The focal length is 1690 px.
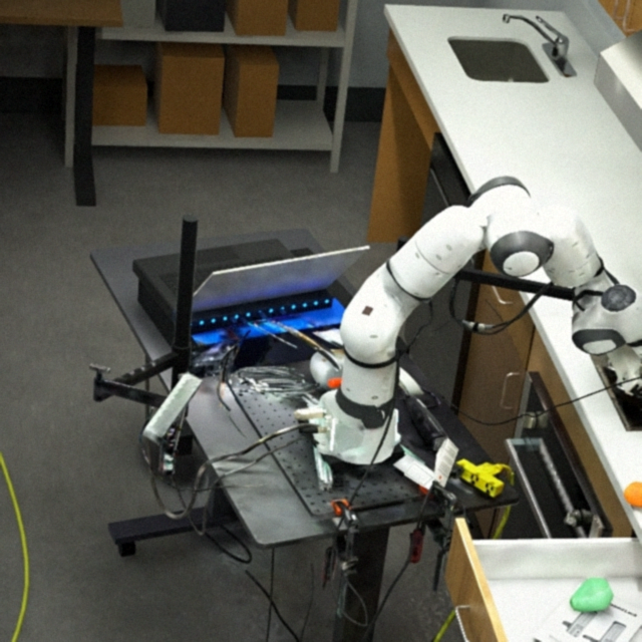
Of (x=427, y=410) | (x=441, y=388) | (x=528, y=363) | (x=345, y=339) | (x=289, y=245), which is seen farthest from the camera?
(x=441, y=388)

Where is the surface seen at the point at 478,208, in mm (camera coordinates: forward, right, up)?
(3251, 304, 217)

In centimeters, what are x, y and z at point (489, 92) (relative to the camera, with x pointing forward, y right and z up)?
(504.4, 50.1, 68.0)

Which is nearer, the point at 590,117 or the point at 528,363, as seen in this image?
the point at 528,363

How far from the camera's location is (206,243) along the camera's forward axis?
14.305 feet

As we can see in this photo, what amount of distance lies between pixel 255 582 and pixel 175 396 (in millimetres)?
1300

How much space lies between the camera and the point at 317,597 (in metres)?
4.351

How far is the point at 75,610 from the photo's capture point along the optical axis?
4.217 meters

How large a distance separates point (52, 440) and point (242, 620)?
901 millimetres

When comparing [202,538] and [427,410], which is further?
[202,538]

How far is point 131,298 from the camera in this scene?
408.5 cm

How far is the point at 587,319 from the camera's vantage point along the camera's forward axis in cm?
348.1

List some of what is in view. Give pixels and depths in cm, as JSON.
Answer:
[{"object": "green lumpy toy", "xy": [597, 596], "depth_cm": 325.9}, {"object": "yellow power splitter", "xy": [484, 477], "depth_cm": 353.1}, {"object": "laptop", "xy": [268, 265], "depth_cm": 363.3}]

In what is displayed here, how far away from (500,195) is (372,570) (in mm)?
883

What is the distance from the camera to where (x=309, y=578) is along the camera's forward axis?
4413mm

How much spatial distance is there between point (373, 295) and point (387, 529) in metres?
0.537

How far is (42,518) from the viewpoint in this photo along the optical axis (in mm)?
4514

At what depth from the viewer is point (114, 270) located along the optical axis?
419.2 cm
